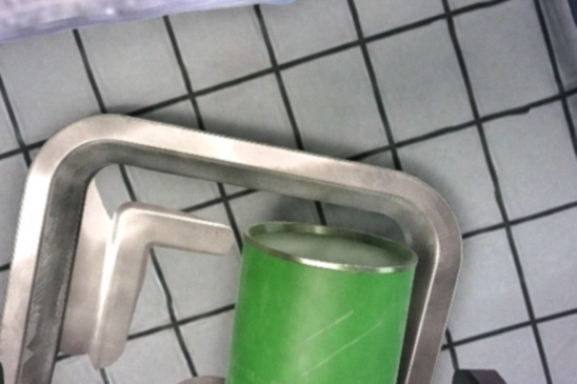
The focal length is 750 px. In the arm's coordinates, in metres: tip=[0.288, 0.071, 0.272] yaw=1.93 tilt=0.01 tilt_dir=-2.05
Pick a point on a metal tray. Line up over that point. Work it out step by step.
Metal tray: at (57, 246)
Where the gripper would land: (233, 221)
Gap right in the picture ~ -0.074 m
Gap up in the picture ~ -0.011 m
Picture right, in the arm's axes = (cos(yaw), sin(yaw)) = (cos(1.93), sin(1.93)) = (-0.352, 0.936)
Picture up, in the arm's axes = (-sin(yaw), cos(yaw)) = (-0.936, -0.352)
Move = gap right * picture right + gap up * picture up = -0.074 * (-0.352, 0.936) + (-0.011) * (-0.936, -0.352) = (0.036, -0.065) m
New position = tip + move = (0.288, 0.071) + (0.036, -0.065) = (0.324, 0.006) m
Distance to move = sqrt(0.036**2 + (-0.065)**2) = 0.074 m
Lined up already (within 0.02 m)? 0.074 >= 0.02, so no
